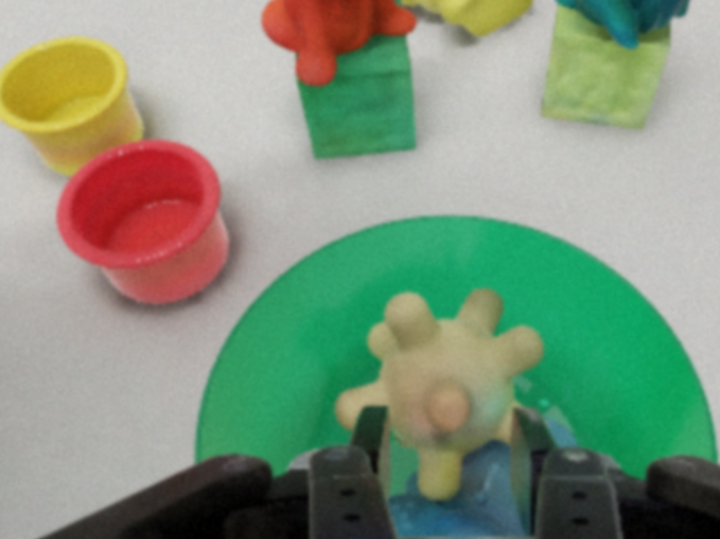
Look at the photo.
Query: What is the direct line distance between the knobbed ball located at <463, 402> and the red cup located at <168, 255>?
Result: 147 millimetres
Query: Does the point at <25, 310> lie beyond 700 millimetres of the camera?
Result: no
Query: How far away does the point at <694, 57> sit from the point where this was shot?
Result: 399 millimetres
